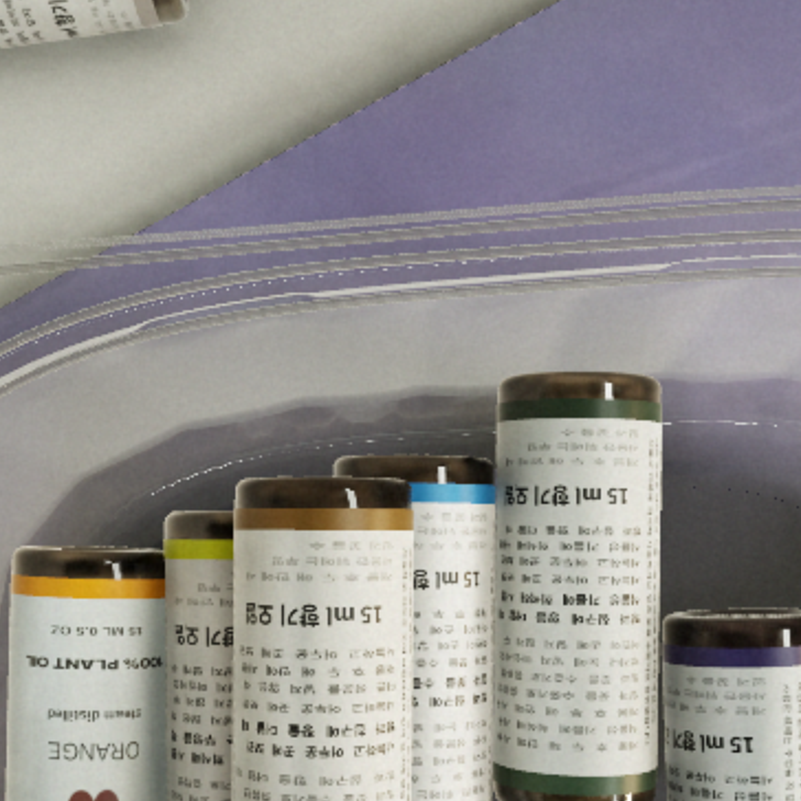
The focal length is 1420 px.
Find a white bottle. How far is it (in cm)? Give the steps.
Pixel: (357, 632)
Endpoints: (233, 728), (411, 729)
Span in pixels = √((411 - 233)² + (729 - 728)²) = 178 px
Real span ≈ 2.3 cm
Depth = focal length · real span / span in pixels = 1420 · 2.3 / 178 = 18.3 cm
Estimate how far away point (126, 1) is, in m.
0.209
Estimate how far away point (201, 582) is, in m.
0.199
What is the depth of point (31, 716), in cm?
20.0
